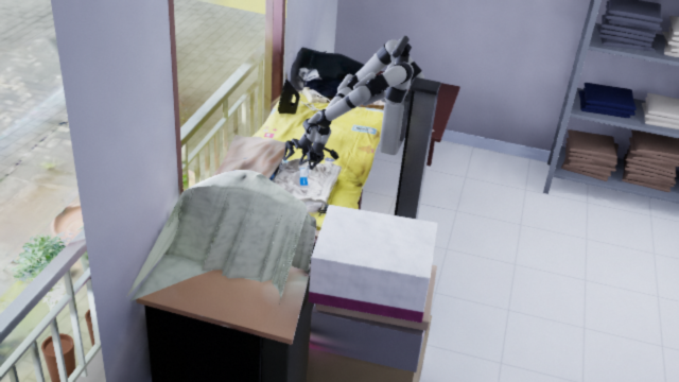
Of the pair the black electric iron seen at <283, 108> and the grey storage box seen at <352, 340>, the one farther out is the black electric iron.
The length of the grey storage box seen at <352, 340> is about 0.46 m.
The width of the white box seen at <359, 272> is 0.46 m.
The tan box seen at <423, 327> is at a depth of 3.16 m.
